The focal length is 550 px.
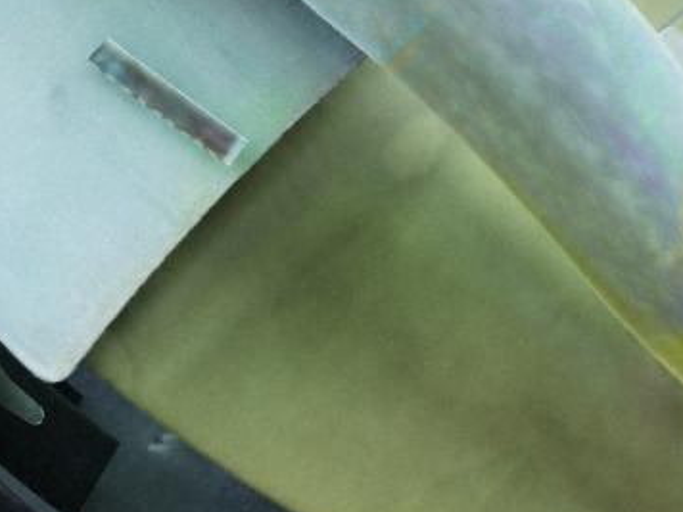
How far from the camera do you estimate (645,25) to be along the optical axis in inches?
5.69

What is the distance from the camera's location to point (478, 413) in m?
0.21

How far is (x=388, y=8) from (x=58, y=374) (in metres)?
0.15

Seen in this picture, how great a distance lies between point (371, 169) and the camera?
0.715ft

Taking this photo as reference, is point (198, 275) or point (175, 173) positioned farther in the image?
point (198, 275)

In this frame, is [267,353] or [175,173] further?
[267,353]

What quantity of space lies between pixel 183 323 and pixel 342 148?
0.09 meters

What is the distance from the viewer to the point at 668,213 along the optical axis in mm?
145

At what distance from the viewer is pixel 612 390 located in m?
0.23

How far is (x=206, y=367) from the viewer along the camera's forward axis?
0.610 ft

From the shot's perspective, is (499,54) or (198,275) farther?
(198,275)

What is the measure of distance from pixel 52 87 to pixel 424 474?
191mm

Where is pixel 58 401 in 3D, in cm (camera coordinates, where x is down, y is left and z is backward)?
(20.0, 40.5, -68.5)

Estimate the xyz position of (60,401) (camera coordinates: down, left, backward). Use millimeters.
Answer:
(200, 402, -686)

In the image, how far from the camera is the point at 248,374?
0.19 m

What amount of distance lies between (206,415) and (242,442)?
0.02 m

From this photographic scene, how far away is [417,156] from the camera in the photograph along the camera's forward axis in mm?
225
